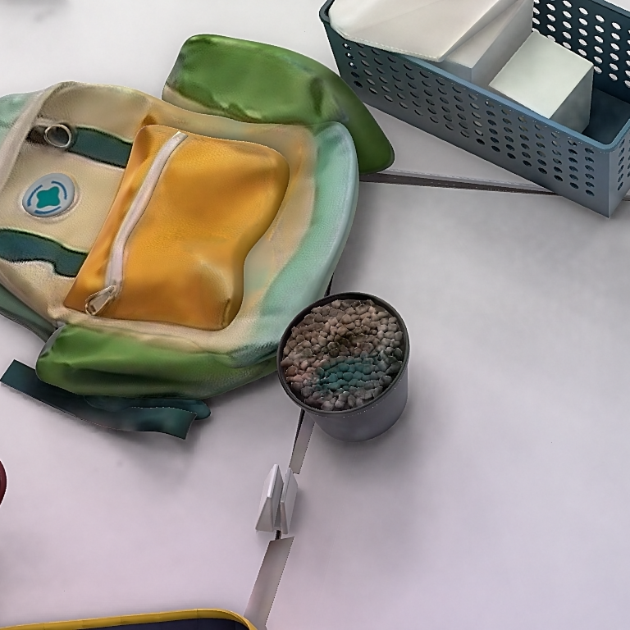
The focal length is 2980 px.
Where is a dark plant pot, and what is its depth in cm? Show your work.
Position in the image: (340, 384)
Opposite edges: (343, 293), (343, 441)
Span in the image = 441 - 293 = 148 px
Actual span ~ 12.4 cm
Depth = focal length * actual span / span in the image = 2980 * 12.4 / 148 = 249.7 cm
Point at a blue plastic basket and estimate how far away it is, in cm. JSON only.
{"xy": [597, 185], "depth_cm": 247.5}
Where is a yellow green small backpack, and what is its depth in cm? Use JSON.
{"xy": [206, 244], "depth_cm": 246.2}
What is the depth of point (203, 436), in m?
2.437
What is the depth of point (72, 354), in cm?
243.3
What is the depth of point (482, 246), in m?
2.515
